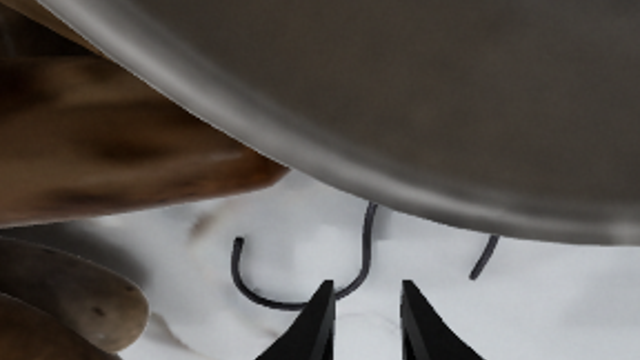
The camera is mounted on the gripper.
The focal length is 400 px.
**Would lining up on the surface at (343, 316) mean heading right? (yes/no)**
no

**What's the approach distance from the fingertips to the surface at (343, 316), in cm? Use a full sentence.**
In the pointing direction, the distance still to close between the jaws and the surface at (343, 316) is 2.6 centimetres.

